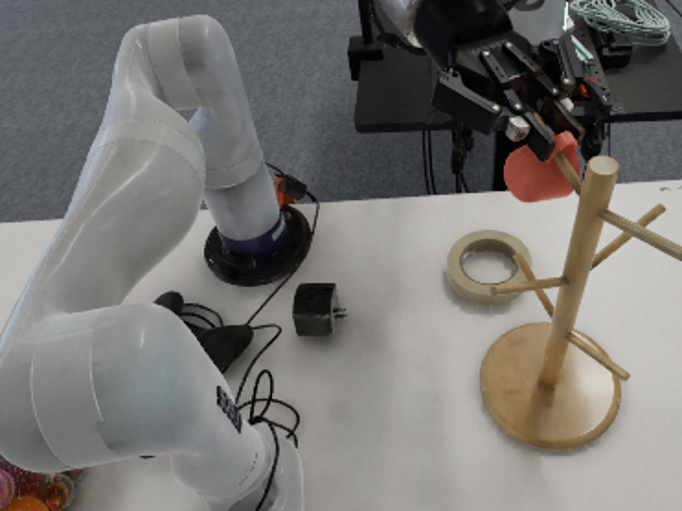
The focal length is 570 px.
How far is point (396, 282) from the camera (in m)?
0.800
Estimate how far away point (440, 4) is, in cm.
48.4
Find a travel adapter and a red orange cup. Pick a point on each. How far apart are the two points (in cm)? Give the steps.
Travel adapter: at (315, 298), depth ≈ 73.2 cm
Red orange cup: at (552, 184), depth ≈ 47.2 cm
Gap in the image plane ≈ 26.0 cm
Depth gap = 73.2 − 47.2 = 26.0 cm
Total distance = √(gap in the image plane² + depth gap²) = √(26.0² + 26.0²) = 36.8 cm
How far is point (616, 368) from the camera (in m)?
0.515
